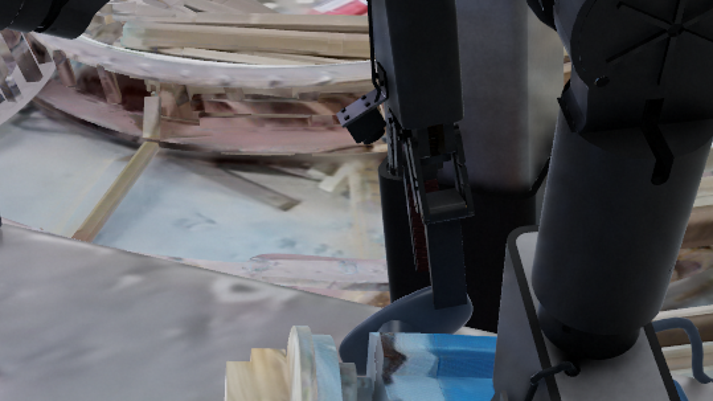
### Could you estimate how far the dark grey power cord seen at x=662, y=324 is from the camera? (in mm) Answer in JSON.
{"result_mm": 782}

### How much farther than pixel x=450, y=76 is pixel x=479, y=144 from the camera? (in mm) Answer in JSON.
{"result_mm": 340}

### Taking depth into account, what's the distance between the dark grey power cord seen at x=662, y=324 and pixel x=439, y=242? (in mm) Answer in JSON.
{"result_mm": 161}

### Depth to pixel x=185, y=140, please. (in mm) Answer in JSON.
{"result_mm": 2559}

